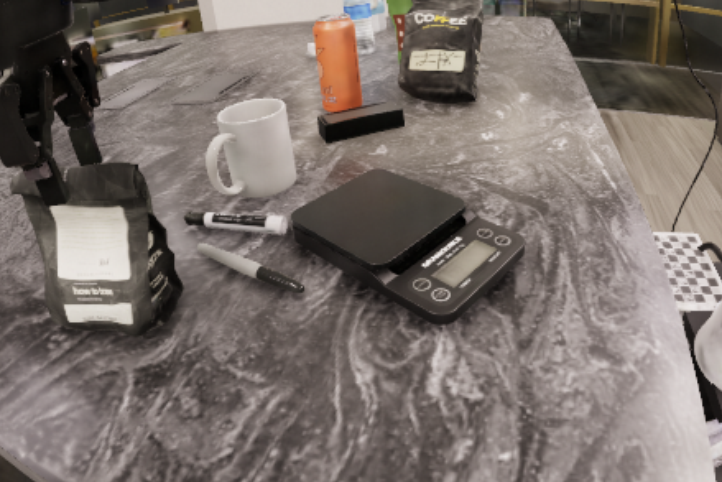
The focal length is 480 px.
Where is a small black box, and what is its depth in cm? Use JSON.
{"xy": [342, 120], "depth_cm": 65.6}
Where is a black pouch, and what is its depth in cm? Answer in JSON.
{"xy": [83, 254], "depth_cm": 36.9}
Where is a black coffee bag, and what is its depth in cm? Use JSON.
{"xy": [435, 48], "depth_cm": 73.2}
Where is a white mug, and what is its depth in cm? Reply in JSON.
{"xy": [254, 132], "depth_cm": 50.7}
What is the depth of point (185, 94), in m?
0.994
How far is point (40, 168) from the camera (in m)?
0.291
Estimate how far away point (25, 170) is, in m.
0.288
